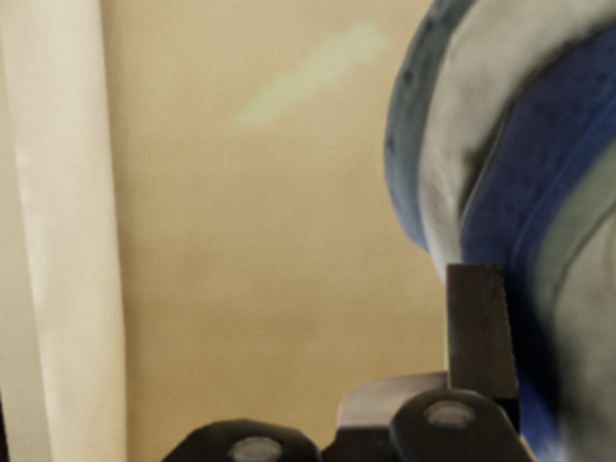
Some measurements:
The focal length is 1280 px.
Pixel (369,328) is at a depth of four hundred eighty-two millimetres.
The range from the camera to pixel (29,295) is three hundred eleven millimetres.
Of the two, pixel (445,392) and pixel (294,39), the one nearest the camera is pixel (445,392).
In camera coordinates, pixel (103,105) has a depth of four hundred twenty-one millimetres.
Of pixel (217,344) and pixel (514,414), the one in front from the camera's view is pixel (514,414).
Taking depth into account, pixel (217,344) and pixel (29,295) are one hundred eighty millimetres apart.
